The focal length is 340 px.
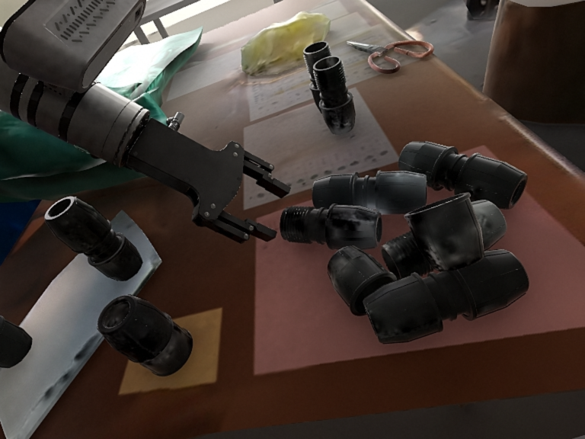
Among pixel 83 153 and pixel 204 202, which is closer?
pixel 204 202

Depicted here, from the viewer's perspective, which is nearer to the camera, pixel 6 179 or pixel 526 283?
pixel 526 283

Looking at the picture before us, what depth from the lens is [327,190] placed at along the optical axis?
34.8 centimetres

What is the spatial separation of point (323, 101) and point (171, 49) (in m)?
0.600

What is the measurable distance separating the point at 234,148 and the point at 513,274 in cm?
25.6

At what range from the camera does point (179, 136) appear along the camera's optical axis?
0.304 m

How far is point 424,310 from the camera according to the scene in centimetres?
23.7

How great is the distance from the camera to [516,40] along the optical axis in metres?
1.299

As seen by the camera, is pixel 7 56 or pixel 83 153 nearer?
pixel 7 56

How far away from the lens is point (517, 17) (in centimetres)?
126.1

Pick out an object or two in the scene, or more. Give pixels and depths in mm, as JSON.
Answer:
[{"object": "scissors", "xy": [372, 50], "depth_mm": 611}, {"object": "black pipe fitting", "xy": [304, 228], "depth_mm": 330}]

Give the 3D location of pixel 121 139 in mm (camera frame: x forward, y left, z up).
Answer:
(268, 137, 64)

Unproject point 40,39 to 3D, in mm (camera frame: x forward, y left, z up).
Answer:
(184, 138, 99)

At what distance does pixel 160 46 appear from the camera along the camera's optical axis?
0.914m

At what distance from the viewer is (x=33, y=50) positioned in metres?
0.184

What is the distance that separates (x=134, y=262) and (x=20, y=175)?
0.254 m

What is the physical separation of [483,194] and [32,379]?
1.567ft

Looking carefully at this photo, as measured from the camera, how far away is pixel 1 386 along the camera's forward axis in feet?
1.158
